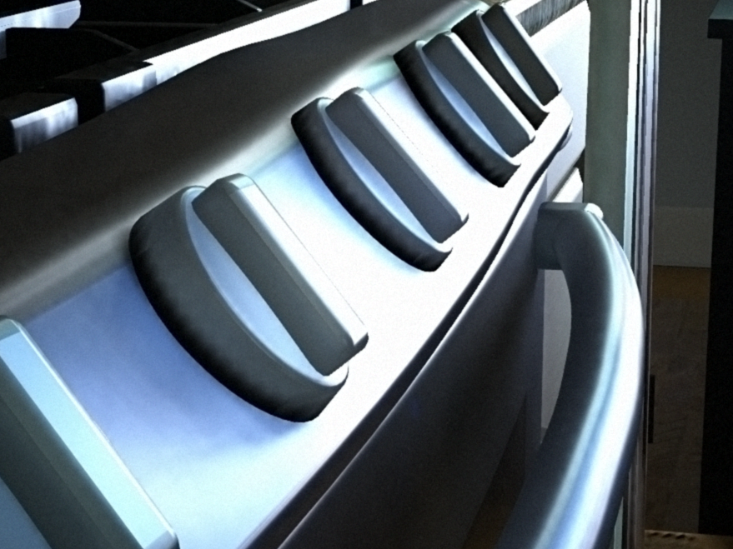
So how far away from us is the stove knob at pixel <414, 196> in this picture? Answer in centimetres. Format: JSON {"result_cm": 52}
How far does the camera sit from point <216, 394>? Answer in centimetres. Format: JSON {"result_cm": 38}
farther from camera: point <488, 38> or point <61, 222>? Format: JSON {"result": "point <488, 38>"}
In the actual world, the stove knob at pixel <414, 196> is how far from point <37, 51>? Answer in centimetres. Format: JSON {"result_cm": 16}
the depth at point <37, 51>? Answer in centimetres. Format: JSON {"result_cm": 62}
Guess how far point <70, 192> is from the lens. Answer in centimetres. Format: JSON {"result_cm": 43}
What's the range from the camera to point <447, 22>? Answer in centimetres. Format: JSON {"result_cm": 78}
